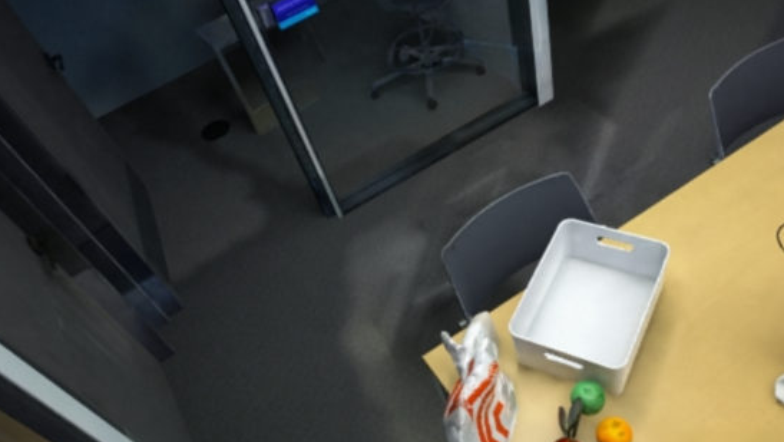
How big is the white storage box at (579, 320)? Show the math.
Physical size ≈ 41.2 cm
Endpoints: (558, 377), (615, 229)
Apparent size = √((615 − 558)² + (377 − 229)²) = 159 px
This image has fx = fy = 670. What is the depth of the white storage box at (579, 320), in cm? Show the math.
Depth = focal length × physical size / apparent size = 670 × 41.2 / 159 = 173.6 cm
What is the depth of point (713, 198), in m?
1.94
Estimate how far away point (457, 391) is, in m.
1.55
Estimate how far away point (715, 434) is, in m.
1.54
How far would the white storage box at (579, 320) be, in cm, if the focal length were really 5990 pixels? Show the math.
Depth = focal length × physical size / apparent size = 5990 × 41.2 / 159 = 1552.1 cm
